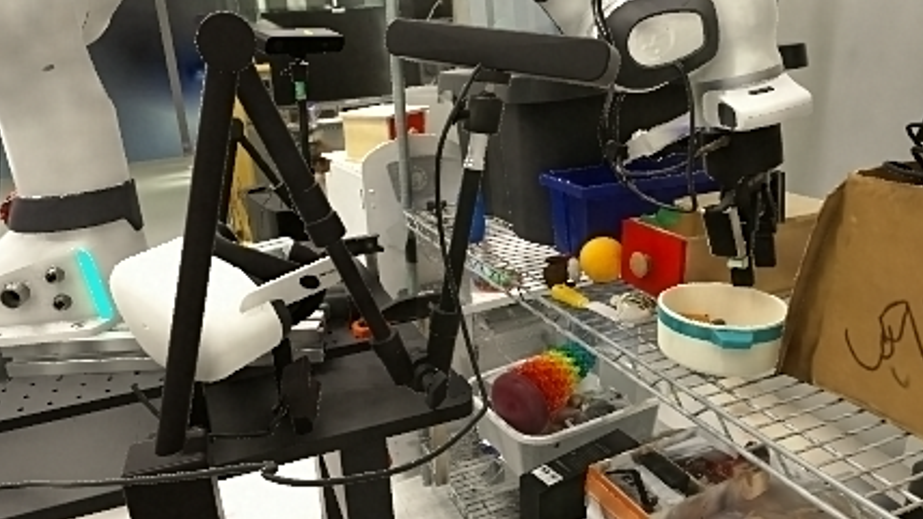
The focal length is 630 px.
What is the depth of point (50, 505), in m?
0.48
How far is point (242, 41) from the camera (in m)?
0.39
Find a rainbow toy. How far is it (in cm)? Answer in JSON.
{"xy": [535, 382], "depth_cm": 135.3}
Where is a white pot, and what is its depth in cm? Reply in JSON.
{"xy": [742, 315], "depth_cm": 71.8}
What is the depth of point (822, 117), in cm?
153.4
